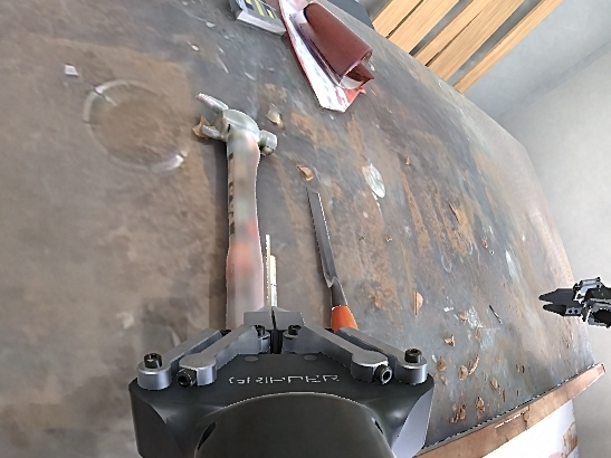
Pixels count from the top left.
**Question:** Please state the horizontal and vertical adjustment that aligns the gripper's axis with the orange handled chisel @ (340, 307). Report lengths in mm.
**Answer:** 69 mm to the right, then 41 mm down.

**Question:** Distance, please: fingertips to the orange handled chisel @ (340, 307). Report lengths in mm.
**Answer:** ~148 mm.

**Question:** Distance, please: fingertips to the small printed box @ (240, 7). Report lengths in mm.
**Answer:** ~401 mm.

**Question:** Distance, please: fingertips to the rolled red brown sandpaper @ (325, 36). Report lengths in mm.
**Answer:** ~424 mm.

